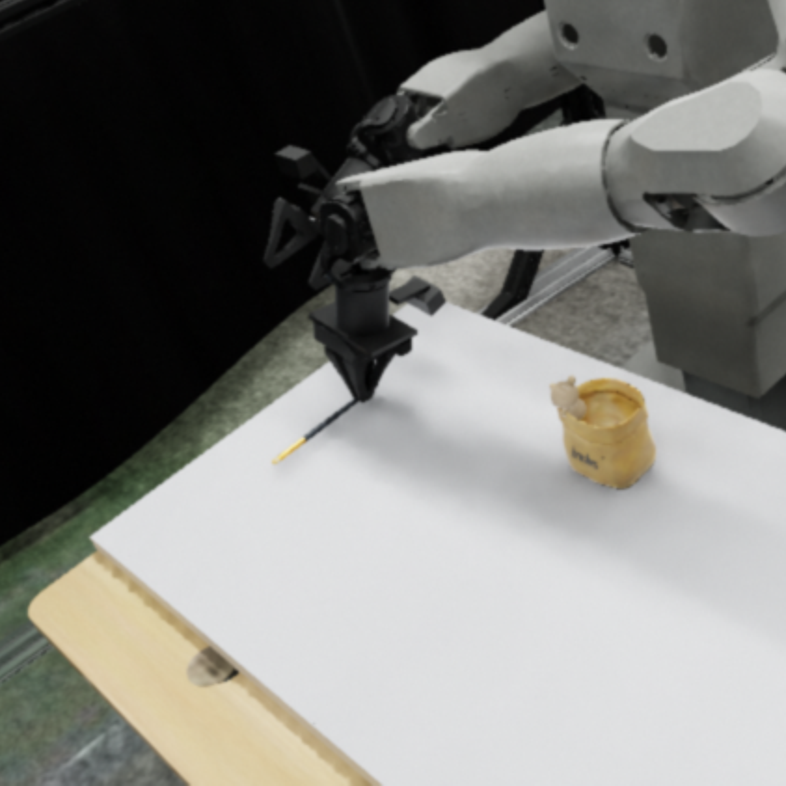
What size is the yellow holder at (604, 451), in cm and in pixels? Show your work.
Real span ≈ 10.8 cm
Edges: (592, 380), (622, 489)
Span in the image = √((622 − 592)² + (489 − 380)²) = 113 px
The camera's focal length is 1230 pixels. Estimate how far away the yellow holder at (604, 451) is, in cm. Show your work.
Distance from the camera = focal length × real span ÷ span in the image = 1230 × 10.8 ÷ 113 = 117.6 cm
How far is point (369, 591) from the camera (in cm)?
113.2
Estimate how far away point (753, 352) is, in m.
1.493
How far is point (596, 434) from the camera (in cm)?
112.1
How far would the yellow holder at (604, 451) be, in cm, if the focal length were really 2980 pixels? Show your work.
Distance from the camera = focal length × real span ÷ span in the image = 2980 × 10.8 ÷ 113 = 284.8 cm
